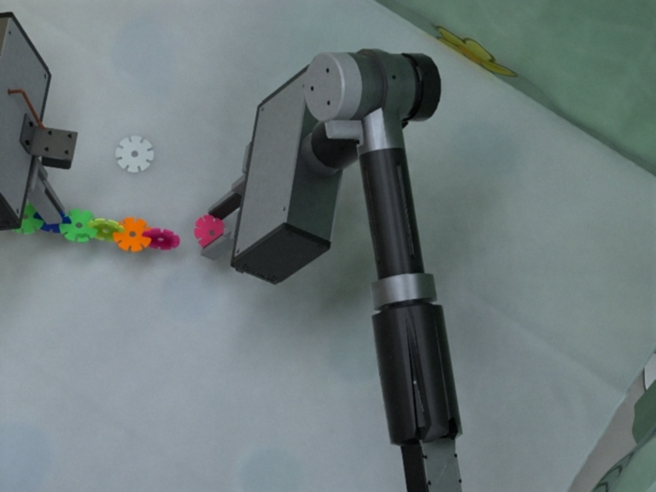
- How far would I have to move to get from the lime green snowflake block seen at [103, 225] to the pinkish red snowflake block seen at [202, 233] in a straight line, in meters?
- 0.08 metres.
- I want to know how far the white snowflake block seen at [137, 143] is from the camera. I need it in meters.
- 2.27 metres.
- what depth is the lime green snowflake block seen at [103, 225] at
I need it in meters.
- 2.20 metres.
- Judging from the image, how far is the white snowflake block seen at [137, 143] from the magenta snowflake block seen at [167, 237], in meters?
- 0.11 metres.
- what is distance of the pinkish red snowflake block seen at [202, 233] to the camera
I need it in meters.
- 2.20 metres.
